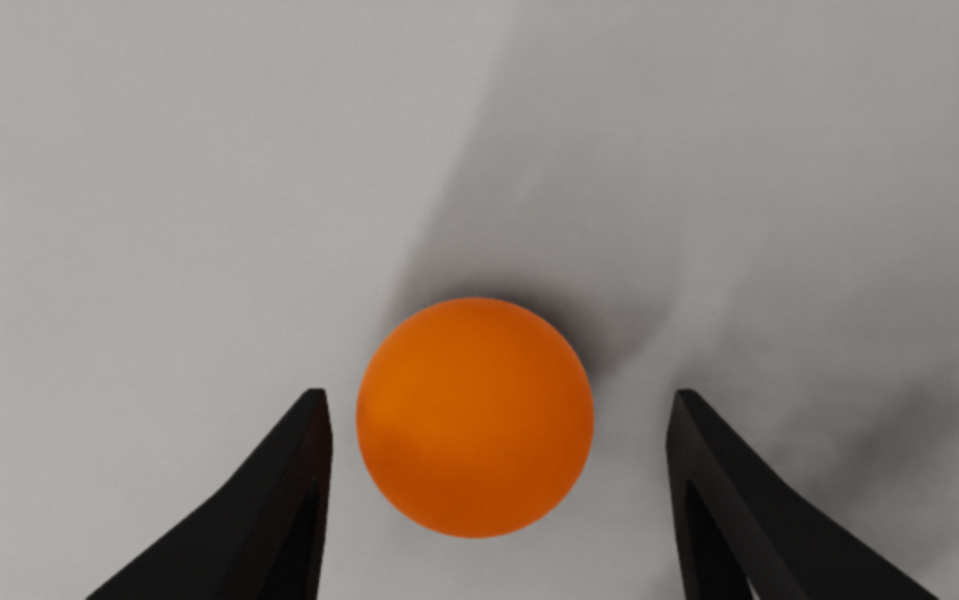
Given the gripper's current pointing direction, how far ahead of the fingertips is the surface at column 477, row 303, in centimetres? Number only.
0.7

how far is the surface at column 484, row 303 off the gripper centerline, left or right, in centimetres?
0.3 left

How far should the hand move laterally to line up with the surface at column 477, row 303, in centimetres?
0.4 left

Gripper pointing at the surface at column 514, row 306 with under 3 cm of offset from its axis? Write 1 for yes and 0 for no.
1

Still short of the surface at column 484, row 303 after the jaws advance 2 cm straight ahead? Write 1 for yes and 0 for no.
0

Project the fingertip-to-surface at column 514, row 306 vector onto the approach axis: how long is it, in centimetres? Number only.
0.8

